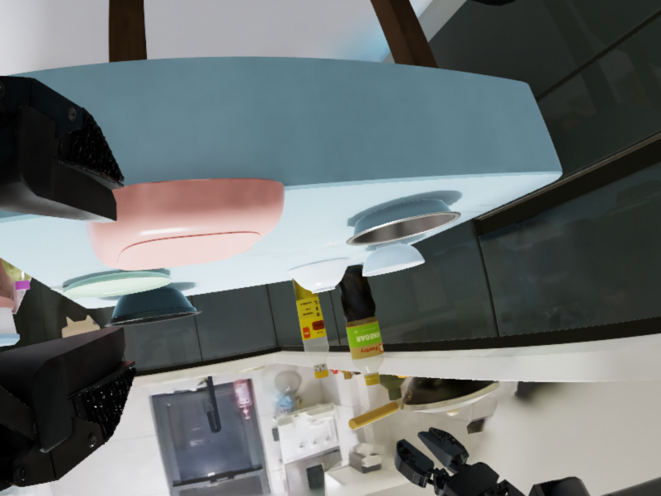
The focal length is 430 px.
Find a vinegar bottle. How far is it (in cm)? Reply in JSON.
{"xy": [363, 357], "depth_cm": 80.9}
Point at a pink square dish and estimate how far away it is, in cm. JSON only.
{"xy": [181, 225], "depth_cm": 23.8}
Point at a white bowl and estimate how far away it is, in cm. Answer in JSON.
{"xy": [331, 276], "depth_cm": 69.9}
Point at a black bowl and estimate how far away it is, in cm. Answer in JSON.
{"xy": [126, 312], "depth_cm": 61.6}
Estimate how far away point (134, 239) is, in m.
0.237
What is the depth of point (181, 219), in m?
0.235
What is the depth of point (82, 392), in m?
0.130
